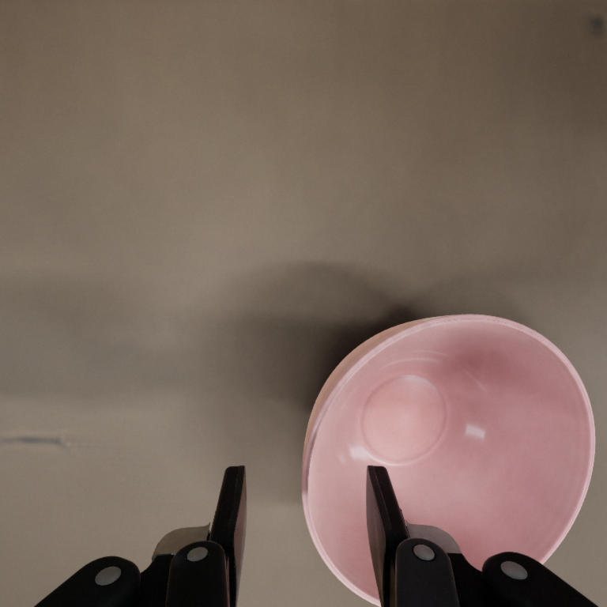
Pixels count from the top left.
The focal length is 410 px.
The spot at pixel <139, 239> to the spot at pixel <289, 311>, how far?
A: 7.4 centimetres
B: 12.5 centimetres
A

Roughly how far is the spot at pixel <91, 299> from the spot at pixel <438, 95> in the actual scene?
A: 46.7 centimetres
B: 29.3 centimetres
C: 11.5 centimetres
D: 18.4 centimetres
D

How far apart are the spot at pixel <339, 526> and the spot at pixel <482, 194> in real space, point to point?
A: 9.9 centimetres
B: 16.9 centimetres
B

What's the distance from my viewpoint to the spot at pixel <289, 311>?
A: 19.2 centimetres
B: 29.9 centimetres
A

The spot at pixel <438, 95> is less than 10 centimetres from camera, true?
A: No
B: Yes
A

Judge whether the spot at pixel <91, 299> lies more than 8 centimetres away from the camera.
A: No
B: Yes
B

